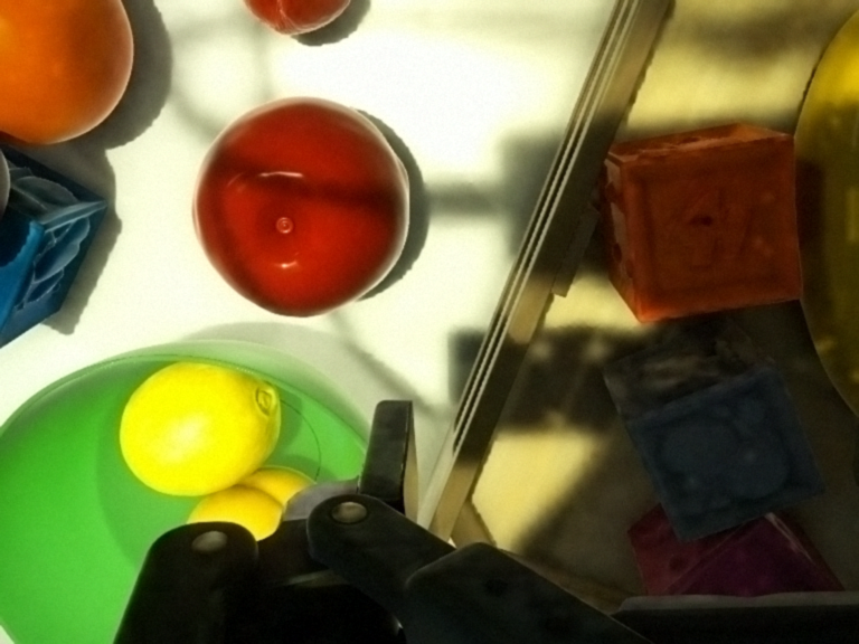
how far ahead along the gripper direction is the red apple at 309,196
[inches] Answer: 3.5
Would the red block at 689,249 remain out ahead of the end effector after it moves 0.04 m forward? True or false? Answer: True
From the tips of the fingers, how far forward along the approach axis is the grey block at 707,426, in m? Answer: 0.097
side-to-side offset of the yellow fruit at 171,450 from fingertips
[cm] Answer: left by 13.5
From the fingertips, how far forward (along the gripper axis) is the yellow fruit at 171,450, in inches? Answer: 4.0
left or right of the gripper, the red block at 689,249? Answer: right
